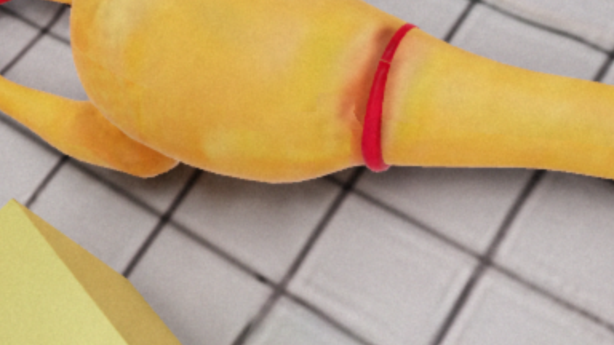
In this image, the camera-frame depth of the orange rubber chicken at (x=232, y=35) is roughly 237 millimetres.
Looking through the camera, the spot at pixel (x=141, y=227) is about 290 millimetres away.
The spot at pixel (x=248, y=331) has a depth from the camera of 266 millimetres.
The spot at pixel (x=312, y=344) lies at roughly 260 millimetres from the camera.
